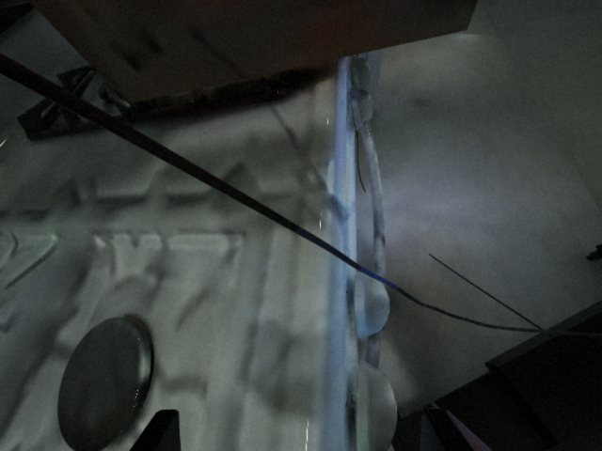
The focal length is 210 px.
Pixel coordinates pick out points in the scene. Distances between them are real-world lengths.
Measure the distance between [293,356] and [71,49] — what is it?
73.8cm

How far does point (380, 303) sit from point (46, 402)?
0.284 meters

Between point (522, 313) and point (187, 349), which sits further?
point (522, 313)

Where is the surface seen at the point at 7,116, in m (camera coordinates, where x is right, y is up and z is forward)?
(-0.508, 0.190, 0.363)

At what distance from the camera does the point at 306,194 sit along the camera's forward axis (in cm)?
17.2

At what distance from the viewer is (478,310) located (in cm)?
86.5

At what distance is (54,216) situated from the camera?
0.809 ft

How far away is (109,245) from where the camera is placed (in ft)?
0.744

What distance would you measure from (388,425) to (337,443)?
0.174ft

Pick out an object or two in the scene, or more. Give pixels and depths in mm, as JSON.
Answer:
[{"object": "burner cap", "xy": [107, 396], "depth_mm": 145}, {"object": "stove knob", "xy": [374, 416], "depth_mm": 153}, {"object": "burner grate", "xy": [281, 78], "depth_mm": 244}]

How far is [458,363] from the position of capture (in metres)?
0.807

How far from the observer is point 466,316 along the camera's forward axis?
2.839 ft

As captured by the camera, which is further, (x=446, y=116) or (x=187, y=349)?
(x=446, y=116)

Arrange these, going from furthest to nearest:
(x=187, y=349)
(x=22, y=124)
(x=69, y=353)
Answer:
(x=22, y=124) → (x=69, y=353) → (x=187, y=349)

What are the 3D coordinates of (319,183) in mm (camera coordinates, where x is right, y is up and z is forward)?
(15, 35, 173)

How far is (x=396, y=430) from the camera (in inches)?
26.89

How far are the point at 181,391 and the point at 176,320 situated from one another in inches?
1.88

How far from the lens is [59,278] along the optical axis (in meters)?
0.224
